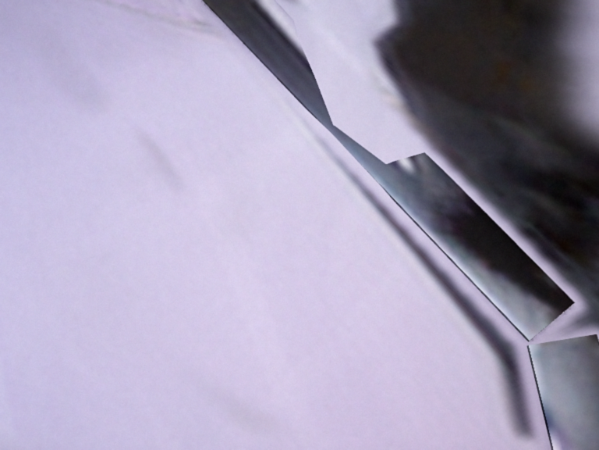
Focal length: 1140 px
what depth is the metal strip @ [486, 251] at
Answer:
38.2 centimetres
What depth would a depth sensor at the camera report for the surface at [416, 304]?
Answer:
37.8 centimetres
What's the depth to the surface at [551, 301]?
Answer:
37.4 centimetres
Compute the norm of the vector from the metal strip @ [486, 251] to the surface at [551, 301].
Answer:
2.7 centimetres
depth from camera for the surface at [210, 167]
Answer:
40.5 centimetres
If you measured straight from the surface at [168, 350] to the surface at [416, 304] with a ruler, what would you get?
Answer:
8.4 centimetres
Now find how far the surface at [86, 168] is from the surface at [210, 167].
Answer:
4.5 centimetres
